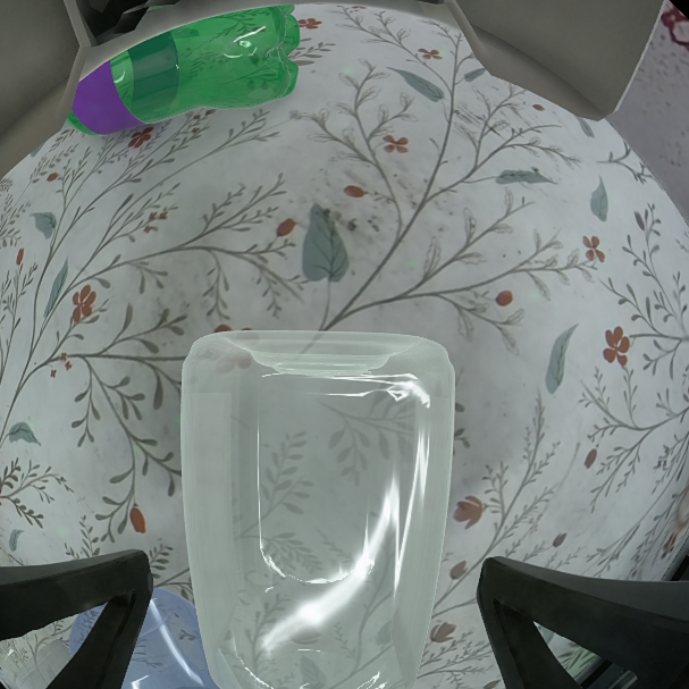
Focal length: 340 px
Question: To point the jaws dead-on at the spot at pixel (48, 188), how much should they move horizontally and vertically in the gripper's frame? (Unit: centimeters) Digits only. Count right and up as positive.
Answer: (-15.7, 15.4)

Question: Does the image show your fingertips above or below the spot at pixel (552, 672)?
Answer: above

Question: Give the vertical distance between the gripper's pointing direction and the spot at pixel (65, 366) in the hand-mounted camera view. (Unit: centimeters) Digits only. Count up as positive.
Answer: 5.5

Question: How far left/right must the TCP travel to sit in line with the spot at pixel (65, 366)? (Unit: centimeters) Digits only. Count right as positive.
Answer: -11.2

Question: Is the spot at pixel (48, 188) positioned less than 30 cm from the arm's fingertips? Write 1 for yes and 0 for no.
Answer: 1

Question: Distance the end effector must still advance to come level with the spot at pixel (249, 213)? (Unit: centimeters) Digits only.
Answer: 5.4

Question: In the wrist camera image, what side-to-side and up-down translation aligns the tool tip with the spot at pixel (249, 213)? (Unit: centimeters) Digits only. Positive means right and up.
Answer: (-2.8, 11.5)

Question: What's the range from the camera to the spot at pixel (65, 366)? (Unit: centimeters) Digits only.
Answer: 11.7

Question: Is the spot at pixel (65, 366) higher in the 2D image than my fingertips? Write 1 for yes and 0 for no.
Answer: 1

